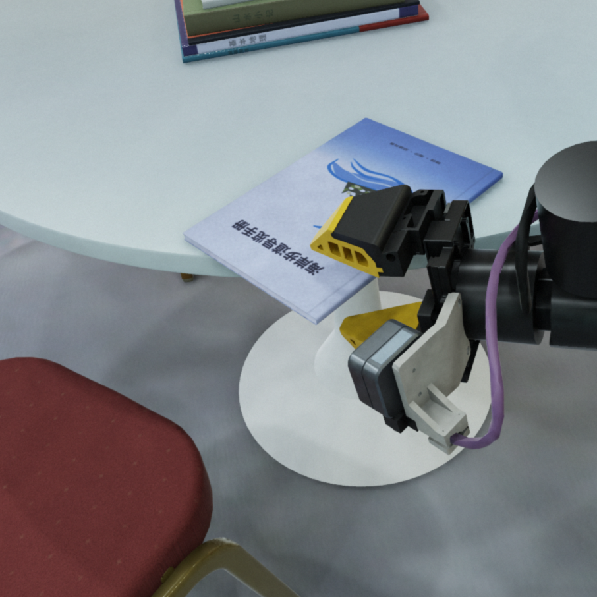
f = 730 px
direct distance the spot at pixel x=161, y=312–the orange notebook at x=283, y=25 (centimeters): 92.5
direct distance the spot at pixel x=299, y=62–the green book at x=195, y=12 (centimeters): 12.4
direct distance the spot at pixel x=139, y=505–the spot at pixel x=509, y=140 (centimeters): 51.1
direct distance the spot at pixel x=461, y=204–the spot at pixel x=427, y=519 (centimeters): 83.9
camera range to the green book at x=195, y=12 (centimeters): 77.0
